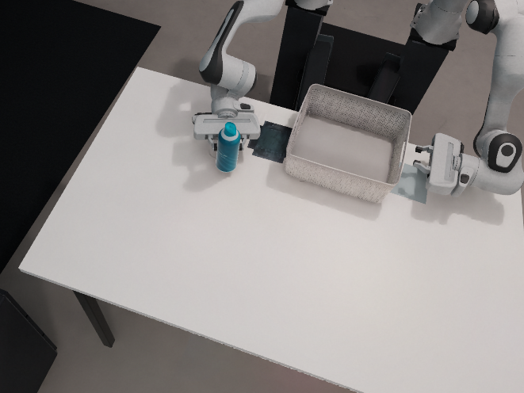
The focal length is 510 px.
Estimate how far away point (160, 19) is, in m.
3.078
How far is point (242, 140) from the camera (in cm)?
151.4
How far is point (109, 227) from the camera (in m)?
1.465
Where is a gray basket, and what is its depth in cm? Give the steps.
Pixel: (342, 153)
Endpoints: (334, 191), (363, 97)
Span in pixels = √((363 - 334)² + (191 - 97)²) = 98 px
Actual span ≈ 32.1 cm
Distance = focal length × actual span / span in pixels = 510 × 32.1 / 98 = 167.1 cm
